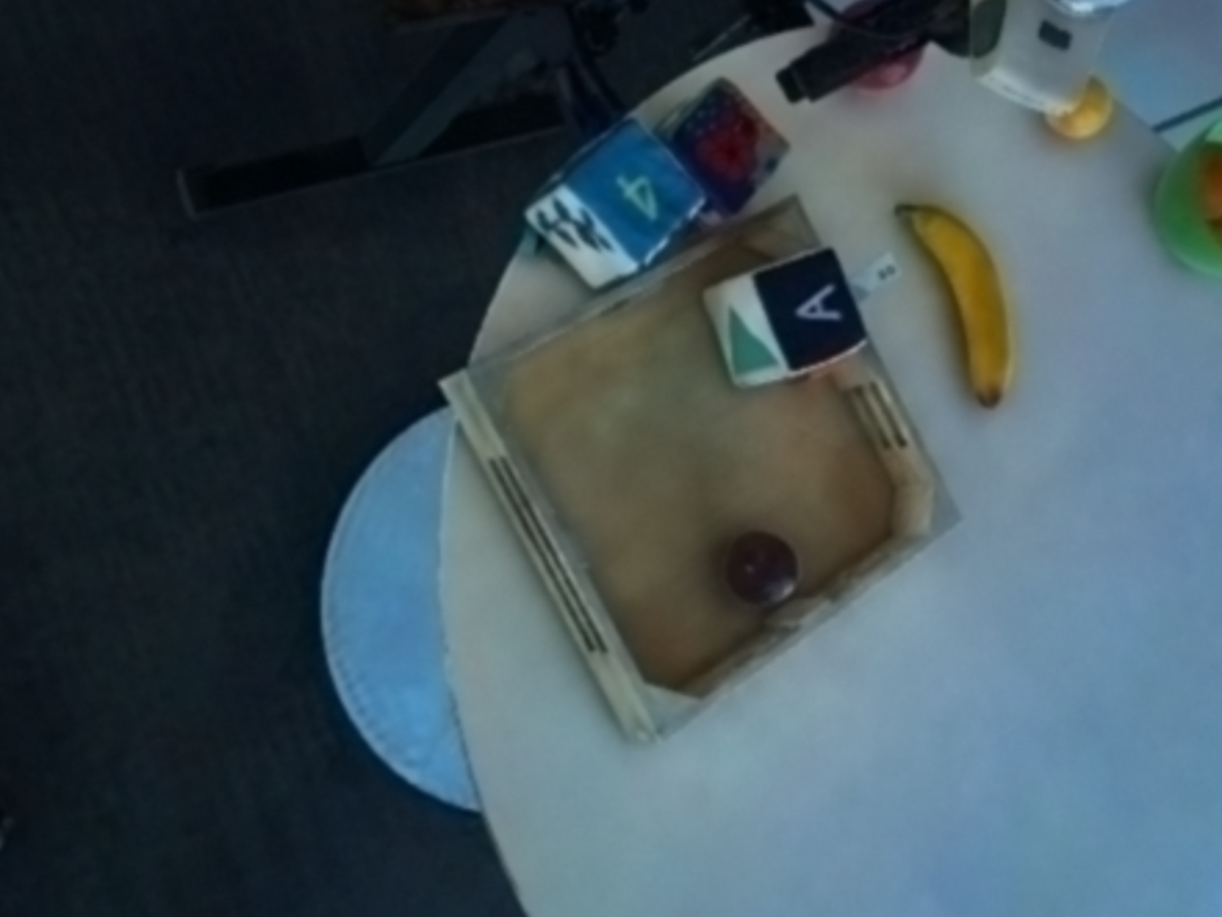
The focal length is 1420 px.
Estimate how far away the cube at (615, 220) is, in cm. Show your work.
True size ≈ 9.0 cm
Endpoints: (562, 167), (650, 255)
Size in the image = √((650 - 562)² + (255 - 167)²) = 124 px
Depth = focal length · true size / size in the image = 1420 · 9.0 / 124 = 103.1 cm
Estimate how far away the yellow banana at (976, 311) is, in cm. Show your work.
True size ≈ 15.8 cm
Endpoints: (930, 205), (1008, 382)
Size in the image = √((1008 - 930)² + (382 - 205)²) = 193 px
Depth = focal length · true size / size in the image = 1420 · 15.8 / 193 = 116.2 cm
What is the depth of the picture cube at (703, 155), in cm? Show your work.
True size ≈ 8.5 cm
Endpoints: (667, 116), (748, 203)
Size in the image = √((748 - 667)² + (203 - 116)²) = 119 px
Depth = focal length · true size / size in the image = 1420 · 8.5 / 119 = 101.4 cm
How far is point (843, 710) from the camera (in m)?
1.067
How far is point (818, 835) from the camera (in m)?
1.038
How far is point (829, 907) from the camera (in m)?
1.031
